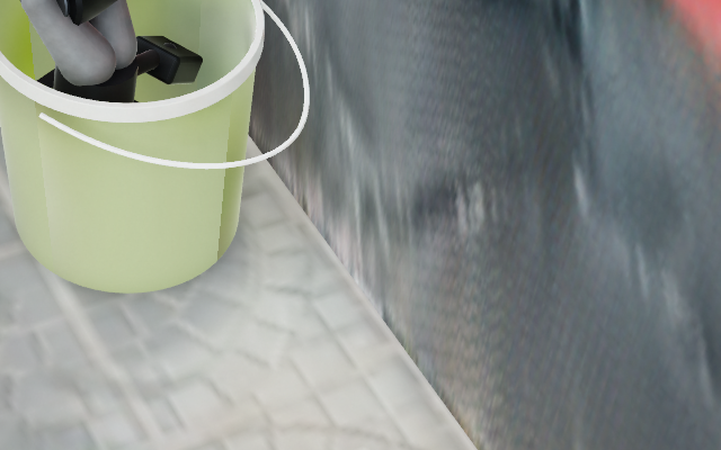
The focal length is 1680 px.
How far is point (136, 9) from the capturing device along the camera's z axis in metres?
1.280

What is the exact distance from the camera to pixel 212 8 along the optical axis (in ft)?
4.115

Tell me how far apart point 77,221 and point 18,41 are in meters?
0.148

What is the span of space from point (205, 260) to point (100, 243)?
0.090 metres

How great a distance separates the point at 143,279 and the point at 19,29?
0.205 meters

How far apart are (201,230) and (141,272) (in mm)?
54

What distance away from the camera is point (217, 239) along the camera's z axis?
1.258 metres

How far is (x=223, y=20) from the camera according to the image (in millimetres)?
1251

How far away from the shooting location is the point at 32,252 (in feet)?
4.126

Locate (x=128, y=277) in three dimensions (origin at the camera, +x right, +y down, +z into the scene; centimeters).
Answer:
(-17.0, 3.9, 123.3)

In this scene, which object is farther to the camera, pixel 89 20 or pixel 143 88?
pixel 143 88

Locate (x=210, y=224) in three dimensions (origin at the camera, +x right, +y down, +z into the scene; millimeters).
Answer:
(-111, 0, 1234)

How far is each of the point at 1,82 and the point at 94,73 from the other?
0.066 meters

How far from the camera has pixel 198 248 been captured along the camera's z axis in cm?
124.2

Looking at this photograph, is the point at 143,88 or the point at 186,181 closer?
the point at 186,181

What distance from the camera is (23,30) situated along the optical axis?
4.055 ft

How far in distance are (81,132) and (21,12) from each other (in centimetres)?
14.9

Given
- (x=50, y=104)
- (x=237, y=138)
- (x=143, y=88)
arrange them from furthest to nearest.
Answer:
(x=143, y=88) > (x=237, y=138) > (x=50, y=104)

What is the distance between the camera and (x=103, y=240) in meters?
1.203

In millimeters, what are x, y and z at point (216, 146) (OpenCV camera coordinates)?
(-101, -55, 1178)

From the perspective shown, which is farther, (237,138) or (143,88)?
(143,88)

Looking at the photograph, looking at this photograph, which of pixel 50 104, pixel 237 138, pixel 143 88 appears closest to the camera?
pixel 50 104

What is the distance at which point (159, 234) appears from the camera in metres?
1.207
